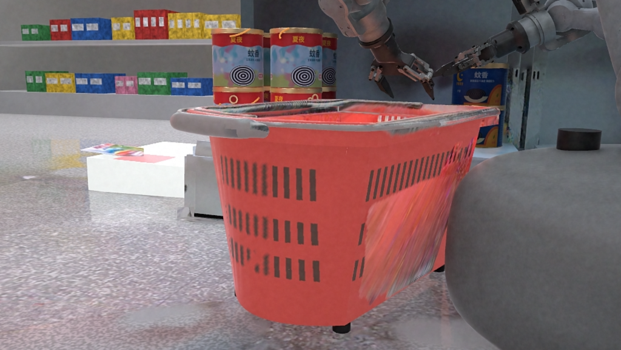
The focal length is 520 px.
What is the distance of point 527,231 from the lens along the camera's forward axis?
57.2 cm

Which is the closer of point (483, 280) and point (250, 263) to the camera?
point (483, 280)

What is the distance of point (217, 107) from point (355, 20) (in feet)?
0.935

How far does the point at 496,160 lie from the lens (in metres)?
0.731

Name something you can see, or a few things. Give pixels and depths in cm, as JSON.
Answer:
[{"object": "red shopping basket", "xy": [333, 223], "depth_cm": 71.2}, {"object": "colourful packet", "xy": [116, 149], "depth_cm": 164.3}]

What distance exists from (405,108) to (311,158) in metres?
0.468

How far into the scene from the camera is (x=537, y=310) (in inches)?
22.15

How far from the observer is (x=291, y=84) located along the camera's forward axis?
4.194ft

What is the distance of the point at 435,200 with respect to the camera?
2.934ft

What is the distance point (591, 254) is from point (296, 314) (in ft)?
1.330

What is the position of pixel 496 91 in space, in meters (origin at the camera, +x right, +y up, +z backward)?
(0.463, 0.208, -1.304)

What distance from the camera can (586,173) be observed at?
0.608 m

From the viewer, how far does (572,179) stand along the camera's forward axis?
0.586 metres

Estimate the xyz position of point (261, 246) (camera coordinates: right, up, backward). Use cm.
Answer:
(-7.2, -10.3, -75.9)

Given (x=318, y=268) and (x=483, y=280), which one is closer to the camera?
(x=483, y=280)

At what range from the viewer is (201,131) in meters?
0.648

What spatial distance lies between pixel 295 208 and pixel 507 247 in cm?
27.7
